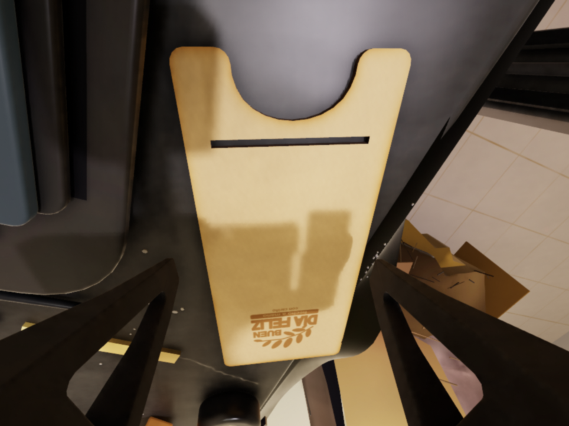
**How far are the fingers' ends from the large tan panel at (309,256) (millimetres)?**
27 millimetres

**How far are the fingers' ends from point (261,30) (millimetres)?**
91 millimetres

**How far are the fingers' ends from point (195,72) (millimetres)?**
82 millimetres

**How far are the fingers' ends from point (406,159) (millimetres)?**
78 millimetres

